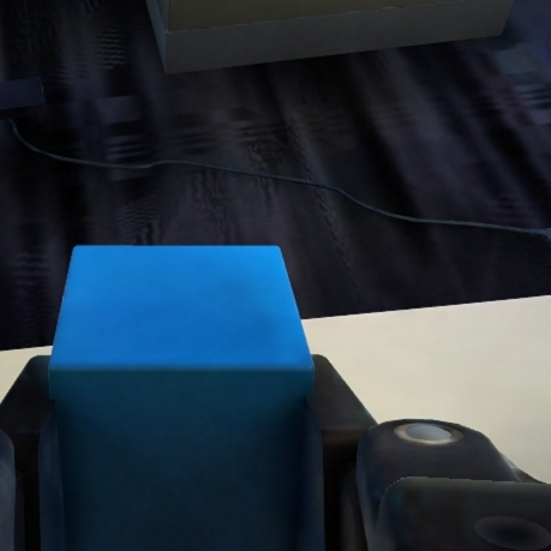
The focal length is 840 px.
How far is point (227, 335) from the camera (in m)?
0.098
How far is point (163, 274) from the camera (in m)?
0.111
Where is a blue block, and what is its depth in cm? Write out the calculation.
Location: (187, 357)
Opposite edges: (49, 398), (303, 398)
Apparent size = 303 - 49 = 254 px
Actual size ≈ 2.8 cm
Depth = focal length · actual size / apparent size = 840 · 2.8 / 254 = 9.3 cm
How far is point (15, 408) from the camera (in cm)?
9.0
